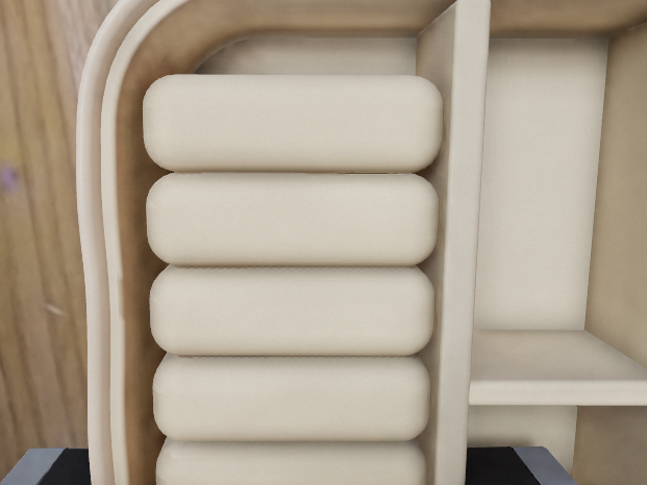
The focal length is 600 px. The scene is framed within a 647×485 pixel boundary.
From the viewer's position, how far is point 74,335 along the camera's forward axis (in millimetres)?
184

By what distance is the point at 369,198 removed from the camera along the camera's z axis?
71 mm

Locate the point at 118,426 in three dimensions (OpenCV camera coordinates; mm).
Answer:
(-25, 22, 72)

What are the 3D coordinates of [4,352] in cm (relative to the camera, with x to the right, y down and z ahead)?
(-9.9, 3.4, 18.4)

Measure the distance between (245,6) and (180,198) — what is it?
0.084 feet

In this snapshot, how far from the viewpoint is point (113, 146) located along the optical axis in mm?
67

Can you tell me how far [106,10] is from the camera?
173 millimetres

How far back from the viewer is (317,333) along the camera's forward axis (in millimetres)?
73

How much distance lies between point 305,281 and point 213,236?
0.040 feet

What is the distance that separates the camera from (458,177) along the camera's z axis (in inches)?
2.75

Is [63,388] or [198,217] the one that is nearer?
[198,217]

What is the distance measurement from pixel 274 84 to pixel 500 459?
0.190 ft

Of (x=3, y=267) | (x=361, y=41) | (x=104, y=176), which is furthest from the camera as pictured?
(x=3, y=267)

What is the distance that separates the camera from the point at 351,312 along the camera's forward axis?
73 millimetres

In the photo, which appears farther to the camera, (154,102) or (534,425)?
(534,425)

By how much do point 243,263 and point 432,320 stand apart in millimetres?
24

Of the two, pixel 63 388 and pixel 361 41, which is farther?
pixel 63 388

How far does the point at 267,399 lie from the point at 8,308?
0.141m

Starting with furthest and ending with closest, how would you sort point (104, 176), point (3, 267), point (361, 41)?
point (3, 267), point (361, 41), point (104, 176)

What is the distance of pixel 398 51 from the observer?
0.089 m

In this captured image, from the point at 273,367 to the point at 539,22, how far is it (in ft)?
0.193

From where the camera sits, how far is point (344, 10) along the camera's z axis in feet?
0.255

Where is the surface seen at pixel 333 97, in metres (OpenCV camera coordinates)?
(0.001, -0.016, 0.069)
